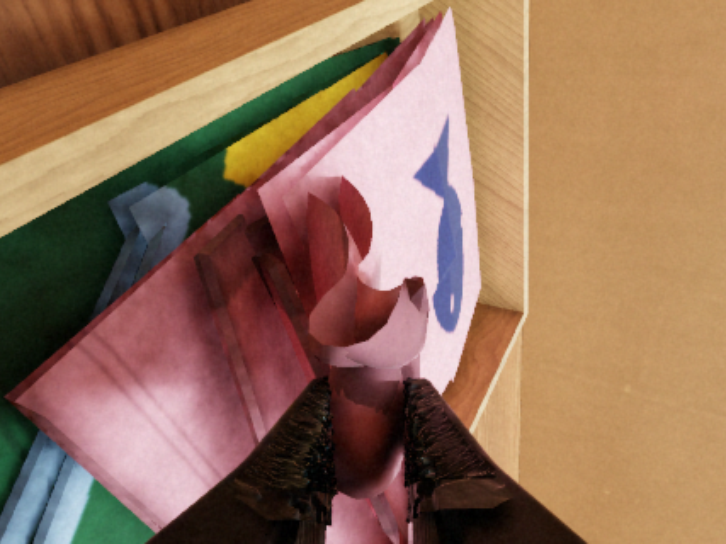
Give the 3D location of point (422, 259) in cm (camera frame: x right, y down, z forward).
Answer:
(2.4, -0.5, 20.1)

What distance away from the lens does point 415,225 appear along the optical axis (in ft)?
0.63

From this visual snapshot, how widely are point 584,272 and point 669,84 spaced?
194 mm

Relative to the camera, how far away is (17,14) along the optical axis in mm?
115

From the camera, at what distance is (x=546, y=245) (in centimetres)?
52.4

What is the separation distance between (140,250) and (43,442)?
0.160 ft

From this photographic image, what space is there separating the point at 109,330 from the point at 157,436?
0.105 feet

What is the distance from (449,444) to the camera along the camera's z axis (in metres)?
0.07

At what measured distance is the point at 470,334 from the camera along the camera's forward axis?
328 mm

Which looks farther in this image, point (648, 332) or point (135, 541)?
point (648, 332)

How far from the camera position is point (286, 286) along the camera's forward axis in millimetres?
123

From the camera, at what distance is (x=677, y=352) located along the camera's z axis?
509mm

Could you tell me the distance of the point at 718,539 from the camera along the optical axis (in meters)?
0.61

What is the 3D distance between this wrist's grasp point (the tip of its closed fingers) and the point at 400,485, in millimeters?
30

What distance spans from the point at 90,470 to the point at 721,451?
2.086ft

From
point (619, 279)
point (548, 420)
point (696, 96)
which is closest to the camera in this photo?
point (696, 96)

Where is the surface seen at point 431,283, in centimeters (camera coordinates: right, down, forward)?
(2.8, 0.5, 21.1)

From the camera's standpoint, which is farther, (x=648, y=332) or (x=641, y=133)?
(x=648, y=332)

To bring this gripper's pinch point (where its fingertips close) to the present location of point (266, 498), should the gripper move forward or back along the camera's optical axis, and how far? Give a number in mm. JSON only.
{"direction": "back", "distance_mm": 45}

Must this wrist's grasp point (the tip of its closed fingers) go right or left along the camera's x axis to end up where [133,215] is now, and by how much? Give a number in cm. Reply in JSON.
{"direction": "left", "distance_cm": 5.7}

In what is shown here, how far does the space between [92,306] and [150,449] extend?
38 millimetres

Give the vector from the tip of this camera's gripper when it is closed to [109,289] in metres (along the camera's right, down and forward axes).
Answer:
(-0.063, -0.022, 0.024)

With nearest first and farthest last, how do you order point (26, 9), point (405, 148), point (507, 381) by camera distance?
point (26, 9) → point (405, 148) → point (507, 381)

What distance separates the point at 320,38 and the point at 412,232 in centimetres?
8.9

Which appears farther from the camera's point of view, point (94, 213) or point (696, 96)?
point (696, 96)

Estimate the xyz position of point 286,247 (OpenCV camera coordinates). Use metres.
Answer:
(-0.021, -0.007, 0.143)

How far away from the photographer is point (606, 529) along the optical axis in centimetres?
70.4
